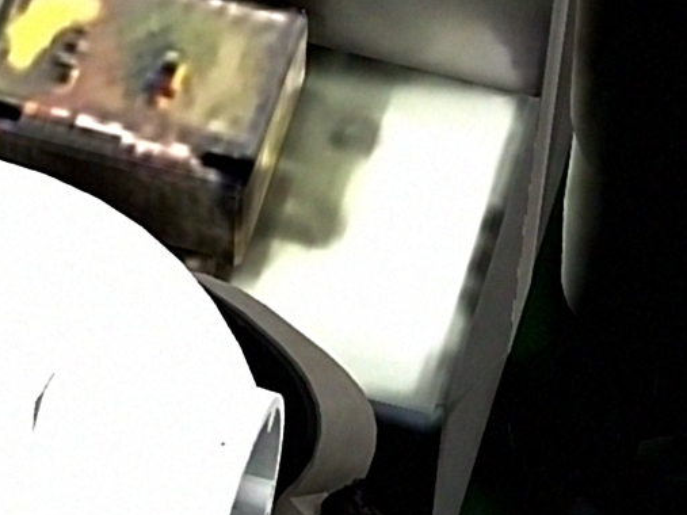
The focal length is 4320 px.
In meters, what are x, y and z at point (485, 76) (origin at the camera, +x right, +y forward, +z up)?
(0.021, 0.647, 0.027)

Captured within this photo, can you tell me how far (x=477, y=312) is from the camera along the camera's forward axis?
2.078 feet

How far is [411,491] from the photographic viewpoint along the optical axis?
2.082 feet

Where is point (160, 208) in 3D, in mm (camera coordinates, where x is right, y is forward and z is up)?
(-26, 624, 7)

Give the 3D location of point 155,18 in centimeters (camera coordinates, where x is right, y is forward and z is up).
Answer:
(-2.8, 63.4, 3.5)

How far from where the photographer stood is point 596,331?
0.580m

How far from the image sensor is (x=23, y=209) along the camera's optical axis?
43.6 cm

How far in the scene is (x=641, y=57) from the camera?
20.75 inches

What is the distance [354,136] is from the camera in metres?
0.643

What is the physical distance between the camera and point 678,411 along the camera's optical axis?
0.704 meters

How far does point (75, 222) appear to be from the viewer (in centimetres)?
43.8

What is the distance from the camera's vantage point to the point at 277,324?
0.489 metres
